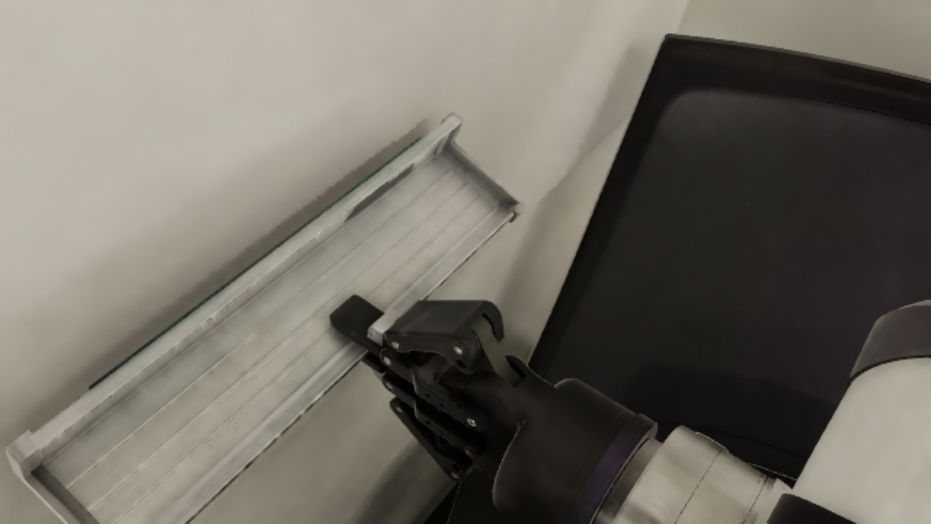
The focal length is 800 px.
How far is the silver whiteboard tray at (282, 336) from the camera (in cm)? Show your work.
Actual size ≈ 30.8 cm
Edge pixels: (56, 515), (500, 182)
Apparent size = √((500 - 56)² + (515 - 182)²) = 555 px
Distance = focal length · actual size / apparent size = 800 · 30.8 / 555 = 44.4 cm
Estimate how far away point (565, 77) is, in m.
0.699
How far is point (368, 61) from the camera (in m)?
0.432
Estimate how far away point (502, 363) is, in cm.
37.0
